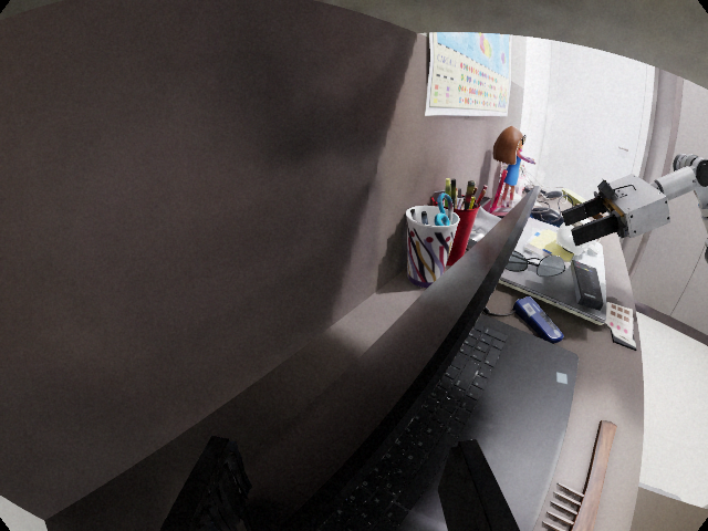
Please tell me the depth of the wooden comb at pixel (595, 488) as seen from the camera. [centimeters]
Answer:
17.5 cm, roughly.
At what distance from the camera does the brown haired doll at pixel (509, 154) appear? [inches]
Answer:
Close to 26.0 in.
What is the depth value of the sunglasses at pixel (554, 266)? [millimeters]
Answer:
Looks like 460 mm.
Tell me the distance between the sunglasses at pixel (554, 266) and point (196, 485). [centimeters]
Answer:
It's about 57.6 cm.
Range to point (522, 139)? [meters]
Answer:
Somewhere near 0.643 m.
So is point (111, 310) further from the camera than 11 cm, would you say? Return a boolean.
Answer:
True
